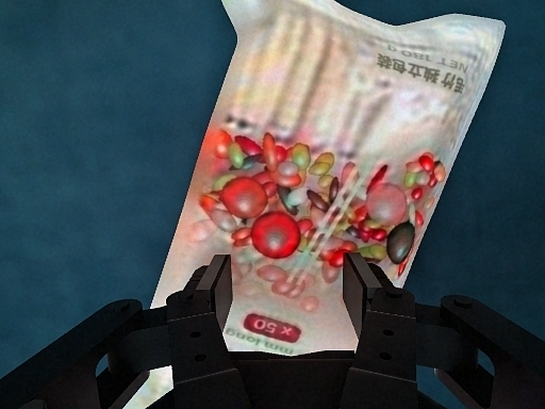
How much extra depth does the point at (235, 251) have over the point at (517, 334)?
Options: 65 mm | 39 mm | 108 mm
65 mm
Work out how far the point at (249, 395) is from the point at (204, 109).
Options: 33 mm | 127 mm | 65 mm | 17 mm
127 mm
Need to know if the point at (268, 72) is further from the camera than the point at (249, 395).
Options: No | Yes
Yes
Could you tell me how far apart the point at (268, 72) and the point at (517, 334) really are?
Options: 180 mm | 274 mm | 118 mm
118 mm
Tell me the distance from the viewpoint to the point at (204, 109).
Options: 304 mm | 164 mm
164 mm
